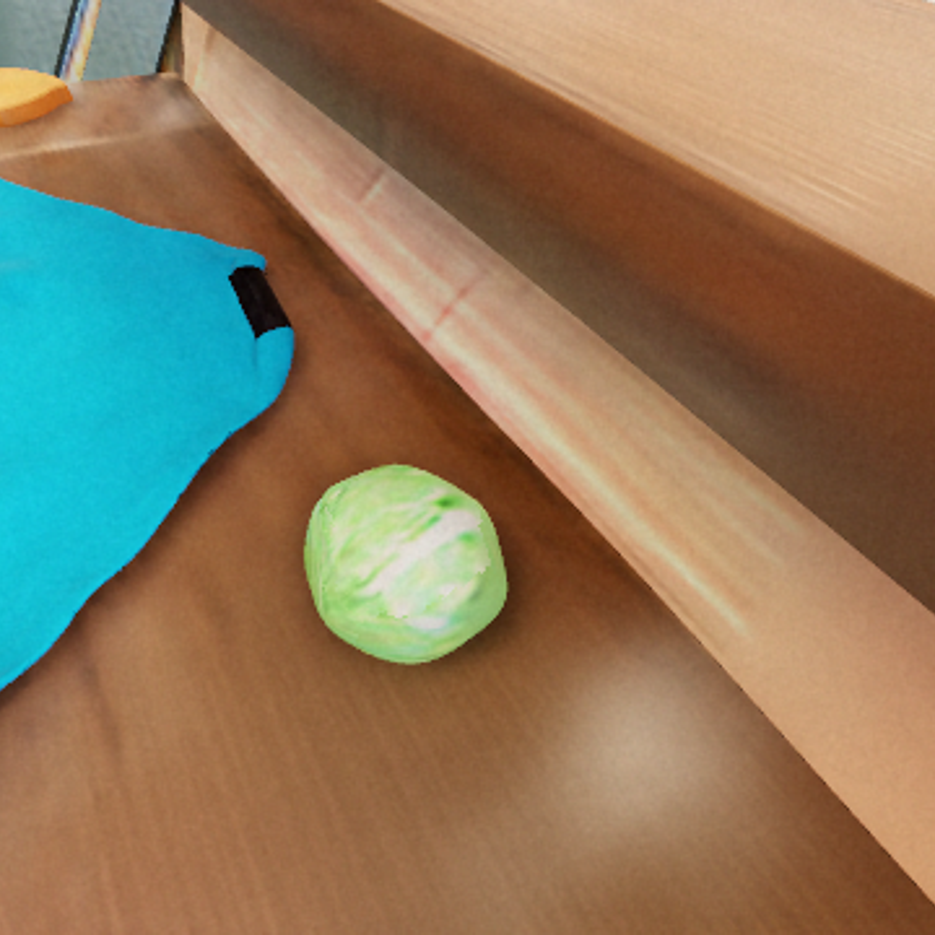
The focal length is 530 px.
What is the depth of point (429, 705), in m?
0.142
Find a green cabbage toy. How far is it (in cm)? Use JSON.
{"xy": [401, 523], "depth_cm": 14.0}
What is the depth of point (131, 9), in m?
0.517
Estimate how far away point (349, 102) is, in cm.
11.2
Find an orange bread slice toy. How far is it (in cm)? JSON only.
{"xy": [14, 97], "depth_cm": 33.1}
